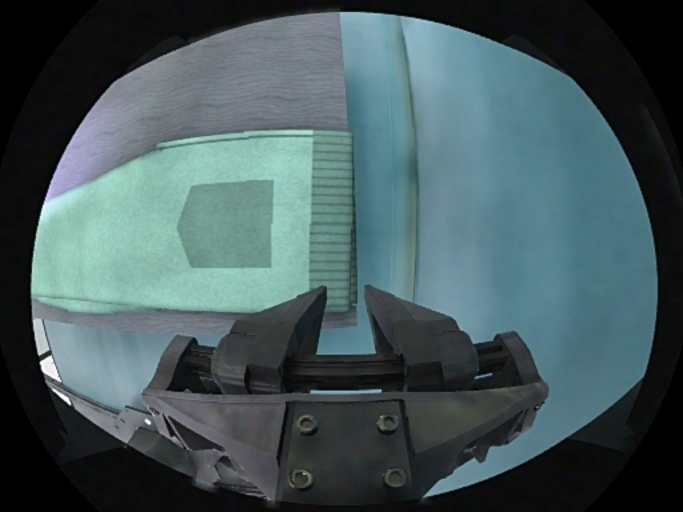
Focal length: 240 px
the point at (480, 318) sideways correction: 13.3 cm right
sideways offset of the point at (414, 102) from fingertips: 9.7 cm right
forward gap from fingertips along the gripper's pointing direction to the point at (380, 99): 20.8 cm
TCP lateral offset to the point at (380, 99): 4.9 cm right
